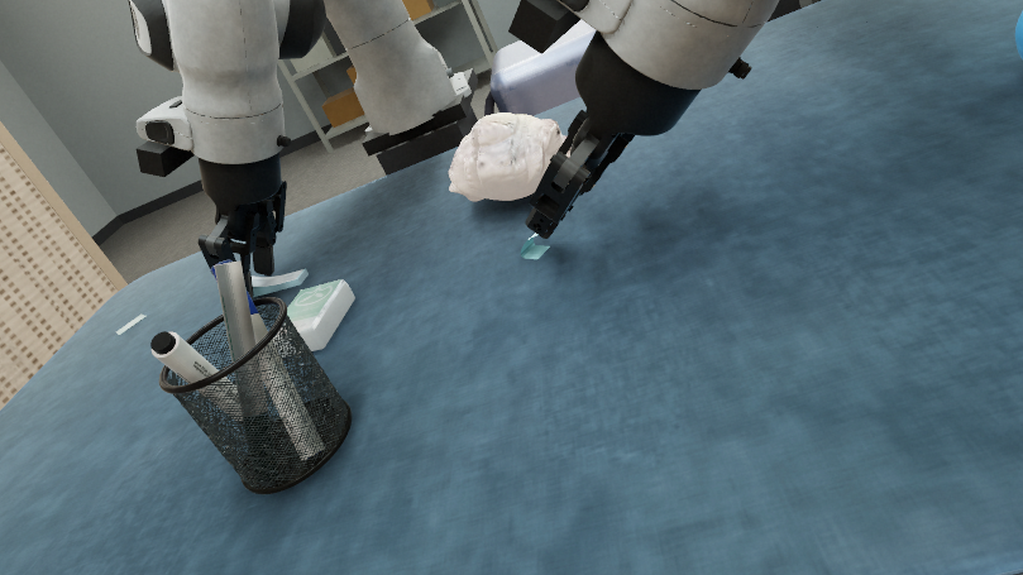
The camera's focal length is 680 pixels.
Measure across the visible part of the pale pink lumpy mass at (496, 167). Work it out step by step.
True size ~ 10.0 cm
Edge pixels: (477, 200), (528, 115)
Size in the image = sqrt((528 - 477)**2 + (200 - 115)**2) = 99 px
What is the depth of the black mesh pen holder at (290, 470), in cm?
46.8
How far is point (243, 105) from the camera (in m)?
0.601
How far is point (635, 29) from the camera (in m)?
0.373
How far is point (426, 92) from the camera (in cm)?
103.2
